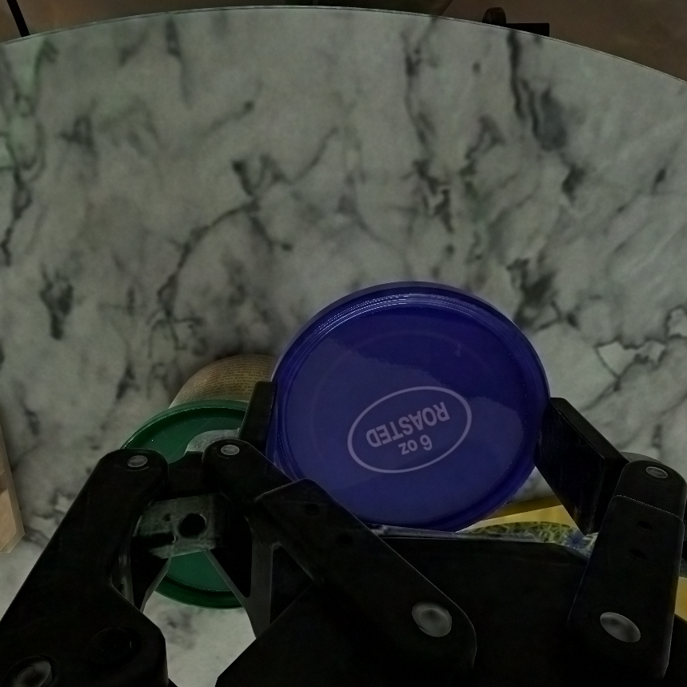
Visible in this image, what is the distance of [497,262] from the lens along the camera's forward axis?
0.809 ft

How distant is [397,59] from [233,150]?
7.9 cm

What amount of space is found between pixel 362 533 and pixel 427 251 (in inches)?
6.95

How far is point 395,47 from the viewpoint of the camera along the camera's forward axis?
8.56 inches

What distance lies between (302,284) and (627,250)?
5.96 inches

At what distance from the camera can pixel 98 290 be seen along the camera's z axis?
23.7 centimetres

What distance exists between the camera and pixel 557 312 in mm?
255

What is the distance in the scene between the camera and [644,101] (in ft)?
0.757

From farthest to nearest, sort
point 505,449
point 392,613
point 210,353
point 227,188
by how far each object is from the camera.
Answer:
point 210,353, point 227,188, point 505,449, point 392,613

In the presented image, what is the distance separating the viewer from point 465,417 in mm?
163

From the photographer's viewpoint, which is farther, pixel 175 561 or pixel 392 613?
pixel 175 561

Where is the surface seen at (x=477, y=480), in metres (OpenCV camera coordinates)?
(0.043, 0.043, 0.171)

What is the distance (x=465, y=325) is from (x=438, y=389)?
2.1cm

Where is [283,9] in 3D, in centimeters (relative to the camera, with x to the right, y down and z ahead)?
(-2.5, -13.7, 21.0)

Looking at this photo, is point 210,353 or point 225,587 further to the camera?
point 210,353

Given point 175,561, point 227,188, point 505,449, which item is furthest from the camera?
point 227,188

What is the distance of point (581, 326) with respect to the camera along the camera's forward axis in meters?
0.258

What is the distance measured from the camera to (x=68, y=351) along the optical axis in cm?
24.5

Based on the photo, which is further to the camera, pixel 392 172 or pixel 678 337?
pixel 678 337

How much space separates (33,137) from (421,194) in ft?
0.560

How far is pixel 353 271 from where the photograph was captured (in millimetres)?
243

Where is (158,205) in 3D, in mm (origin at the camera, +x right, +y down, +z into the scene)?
(-82, -62, 229)
